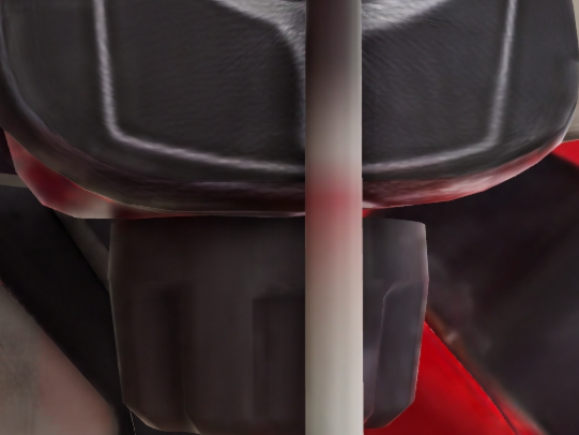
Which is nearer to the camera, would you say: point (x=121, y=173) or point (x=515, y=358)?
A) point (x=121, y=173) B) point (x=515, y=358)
A) point (x=121, y=173)
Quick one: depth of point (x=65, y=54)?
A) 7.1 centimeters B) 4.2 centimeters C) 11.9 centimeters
C) 11.9 centimeters
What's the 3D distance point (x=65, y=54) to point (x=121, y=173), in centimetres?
1.7 centimeters
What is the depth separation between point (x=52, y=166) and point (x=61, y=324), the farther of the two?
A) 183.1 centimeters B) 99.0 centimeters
B) 99.0 centimeters
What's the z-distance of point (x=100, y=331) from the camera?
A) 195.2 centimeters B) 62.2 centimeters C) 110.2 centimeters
C) 110.2 centimeters
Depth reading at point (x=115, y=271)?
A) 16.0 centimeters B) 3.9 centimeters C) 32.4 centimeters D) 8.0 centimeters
A) 16.0 centimeters
